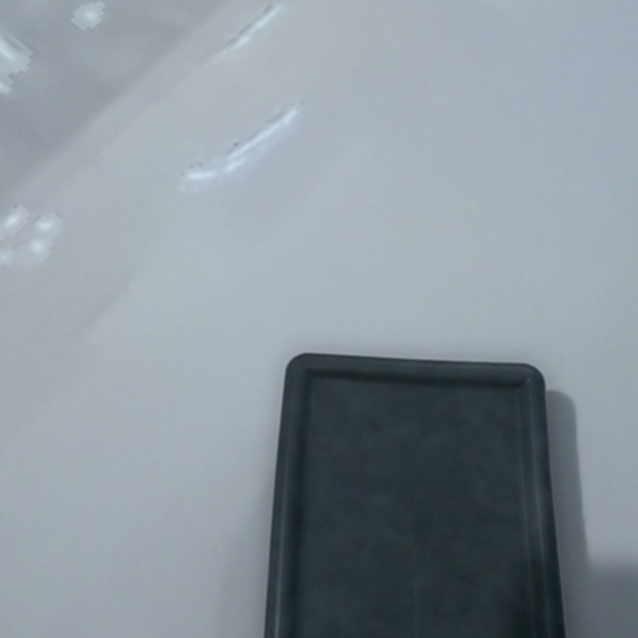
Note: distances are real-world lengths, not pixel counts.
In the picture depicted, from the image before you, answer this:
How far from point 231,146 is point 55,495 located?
0.303ft

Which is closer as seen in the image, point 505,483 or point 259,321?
point 505,483

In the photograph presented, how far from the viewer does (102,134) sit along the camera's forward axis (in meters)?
0.225

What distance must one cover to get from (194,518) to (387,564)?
1.95 inches

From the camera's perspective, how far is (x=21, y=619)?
178 mm

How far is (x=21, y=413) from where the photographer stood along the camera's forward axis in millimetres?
196

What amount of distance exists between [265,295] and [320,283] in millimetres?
13

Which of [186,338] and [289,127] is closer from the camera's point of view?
[186,338]

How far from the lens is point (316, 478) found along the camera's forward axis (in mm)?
156

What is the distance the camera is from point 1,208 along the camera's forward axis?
218 millimetres

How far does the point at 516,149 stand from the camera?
8.31 inches

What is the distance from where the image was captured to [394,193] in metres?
0.209

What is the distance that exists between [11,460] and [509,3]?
0.550 feet

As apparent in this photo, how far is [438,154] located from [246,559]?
10.5 centimetres

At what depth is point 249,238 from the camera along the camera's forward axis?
20.8 centimetres

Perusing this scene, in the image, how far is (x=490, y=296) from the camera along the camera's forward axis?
19.6 cm

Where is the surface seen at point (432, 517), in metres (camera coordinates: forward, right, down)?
(0.153, 0.020, 0.035)

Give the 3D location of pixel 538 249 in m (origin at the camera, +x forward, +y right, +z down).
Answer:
(0.199, 0.051, -0.016)

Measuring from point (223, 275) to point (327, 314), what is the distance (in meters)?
0.027

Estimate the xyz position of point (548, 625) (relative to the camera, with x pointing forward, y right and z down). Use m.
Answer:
(0.143, 0.038, 0.050)

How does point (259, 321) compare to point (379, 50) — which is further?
point (379, 50)

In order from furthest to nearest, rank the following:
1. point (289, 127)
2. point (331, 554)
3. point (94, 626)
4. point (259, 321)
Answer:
point (289, 127), point (259, 321), point (94, 626), point (331, 554)

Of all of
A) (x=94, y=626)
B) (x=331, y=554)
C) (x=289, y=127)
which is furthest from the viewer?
(x=289, y=127)
